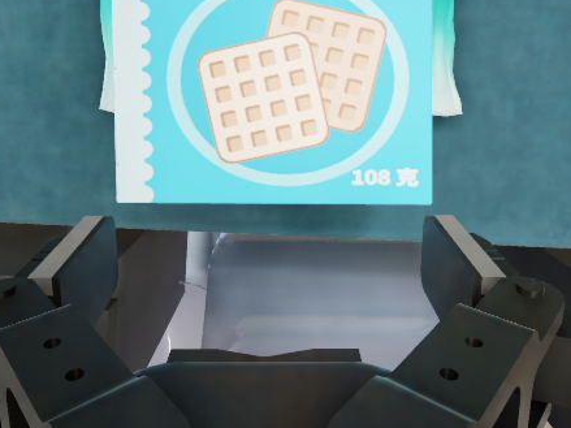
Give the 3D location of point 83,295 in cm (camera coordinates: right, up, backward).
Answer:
(-4.7, -1.8, -12.6)

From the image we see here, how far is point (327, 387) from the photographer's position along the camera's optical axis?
0.081 metres

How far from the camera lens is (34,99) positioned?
317mm

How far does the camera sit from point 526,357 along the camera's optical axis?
82 millimetres

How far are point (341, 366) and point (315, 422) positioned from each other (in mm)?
12

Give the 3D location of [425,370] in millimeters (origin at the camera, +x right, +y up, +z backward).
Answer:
(19, -20, -75)

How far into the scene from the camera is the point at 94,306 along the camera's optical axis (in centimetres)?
13.3

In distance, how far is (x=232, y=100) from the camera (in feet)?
0.723

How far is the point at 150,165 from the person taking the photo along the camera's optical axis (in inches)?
8.95

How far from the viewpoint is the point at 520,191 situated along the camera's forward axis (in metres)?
0.330

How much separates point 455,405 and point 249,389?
0.094 feet

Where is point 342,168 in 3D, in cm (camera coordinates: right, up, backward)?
(2.5, 2.2, -22.7)

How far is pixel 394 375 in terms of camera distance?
0.244ft

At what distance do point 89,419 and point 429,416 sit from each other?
1.51 inches

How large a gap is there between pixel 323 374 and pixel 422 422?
23 millimetres

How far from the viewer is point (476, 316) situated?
3.44 inches
